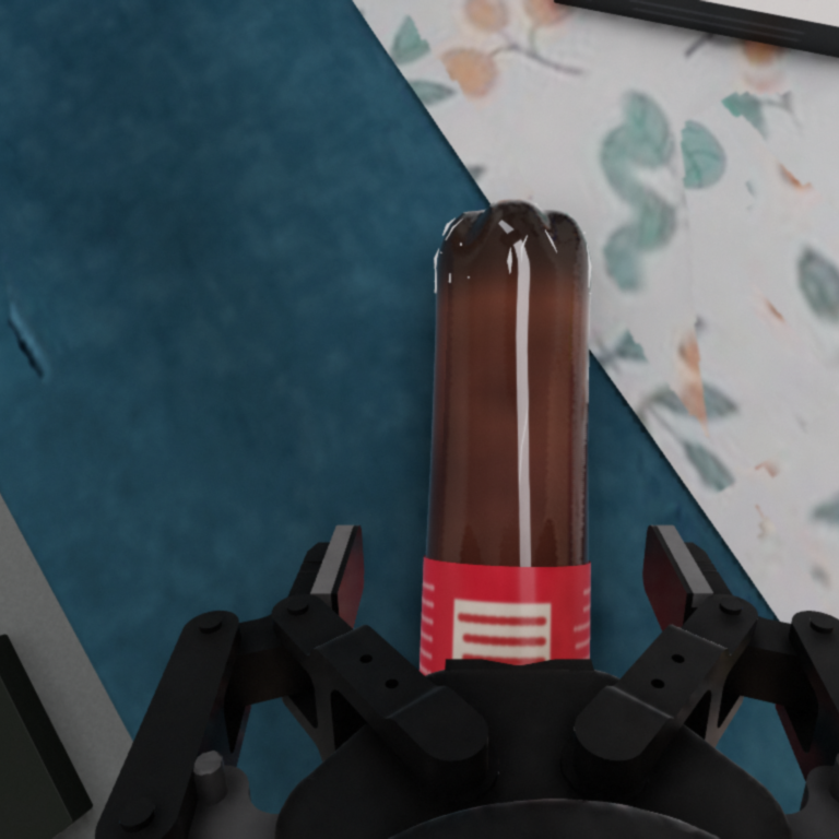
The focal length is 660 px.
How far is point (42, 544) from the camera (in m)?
0.268
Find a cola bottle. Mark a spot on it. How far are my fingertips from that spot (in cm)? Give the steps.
Where the fingertips would meet: at (503, 542), depth ≈ 20.6 cm
Cola bottle: at (506, 318), depth ≈ 22.0 cm
Forward = object depth − fingertip depth = 22.0 − 20.6 = 1.4 cm
Right of the fingertips ≈ 0.2 cm
Down from the fingertips ≈ -7.2 cm
Straight-line distance = √(forward² + right² + down²) = √(1.4² + 0.2² + (-7.2)²) = 7.3 cm
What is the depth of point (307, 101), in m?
0.291
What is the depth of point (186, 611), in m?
0.265
